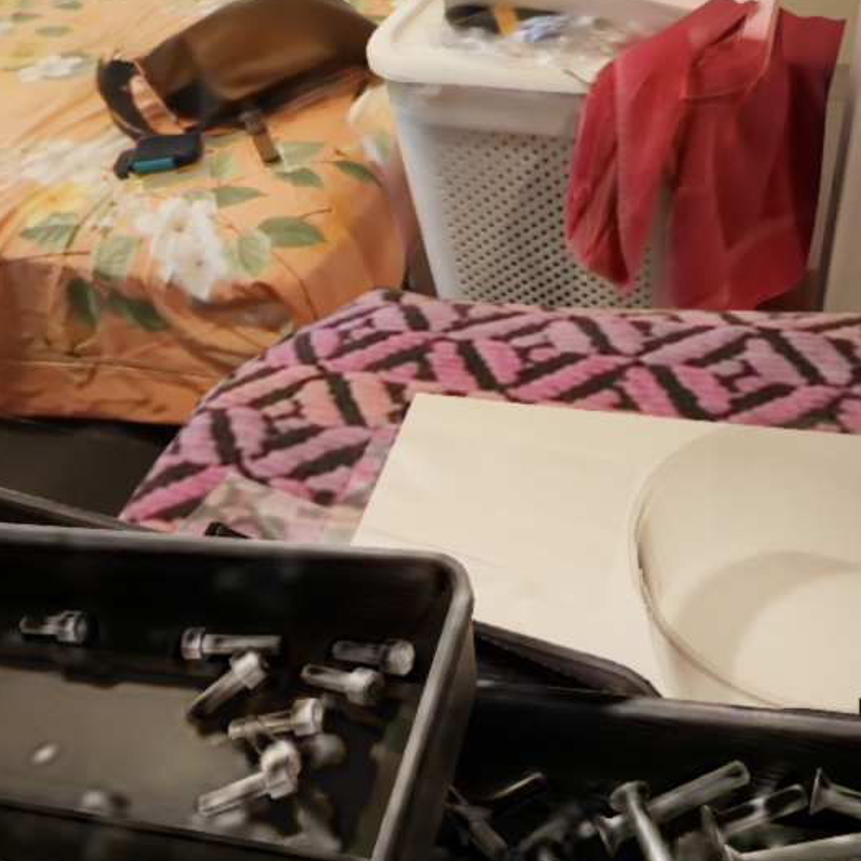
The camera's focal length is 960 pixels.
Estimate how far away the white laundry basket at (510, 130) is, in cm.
103.7
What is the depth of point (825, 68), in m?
1.008
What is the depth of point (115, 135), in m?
1.489
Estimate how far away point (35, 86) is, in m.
1.659
